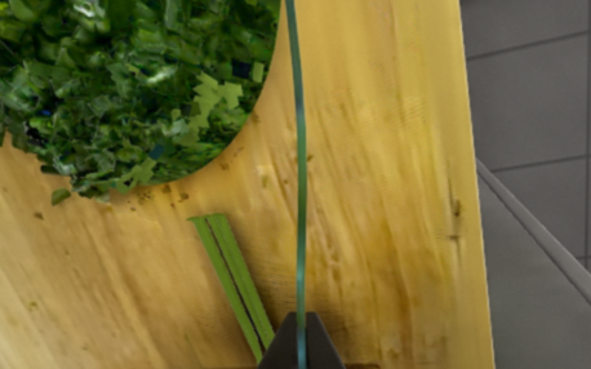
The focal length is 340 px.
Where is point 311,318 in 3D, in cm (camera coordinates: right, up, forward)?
(0.5, -3.7, 9.6)

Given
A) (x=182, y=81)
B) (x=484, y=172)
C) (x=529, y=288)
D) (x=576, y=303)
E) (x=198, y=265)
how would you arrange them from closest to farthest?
(x=182, y=81)
(x=198, y=265)
(x=576, y=303)
(x=529, y=288)
(x=484, y=172)

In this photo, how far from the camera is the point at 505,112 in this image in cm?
92.6

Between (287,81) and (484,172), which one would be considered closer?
(287,81)

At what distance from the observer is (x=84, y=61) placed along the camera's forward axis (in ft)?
0.404

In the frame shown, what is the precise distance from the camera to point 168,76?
0.399 feet

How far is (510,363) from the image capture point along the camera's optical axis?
0.309 metres

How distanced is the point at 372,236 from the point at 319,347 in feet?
0.307

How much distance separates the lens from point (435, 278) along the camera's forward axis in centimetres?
16.8

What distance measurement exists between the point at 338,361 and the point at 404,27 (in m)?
0.119

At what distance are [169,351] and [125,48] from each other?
0.187 metres

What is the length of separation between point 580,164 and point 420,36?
3.624 ft

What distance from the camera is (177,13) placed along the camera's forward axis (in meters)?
0.117

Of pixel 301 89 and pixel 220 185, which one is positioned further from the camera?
pixel 220 185

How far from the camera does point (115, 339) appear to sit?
0.226m

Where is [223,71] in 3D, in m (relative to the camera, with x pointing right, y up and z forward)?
(-0.029, 0.045, 0.138)

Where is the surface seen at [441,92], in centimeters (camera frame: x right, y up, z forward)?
(6.0, 3.8, 13.7)

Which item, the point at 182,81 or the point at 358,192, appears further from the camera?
the point at 358,192

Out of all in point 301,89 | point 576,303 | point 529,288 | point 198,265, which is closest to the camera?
point 301,89

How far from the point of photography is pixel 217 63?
0.445ft

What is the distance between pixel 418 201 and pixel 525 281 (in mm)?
340

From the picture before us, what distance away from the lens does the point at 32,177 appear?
19.0 cm
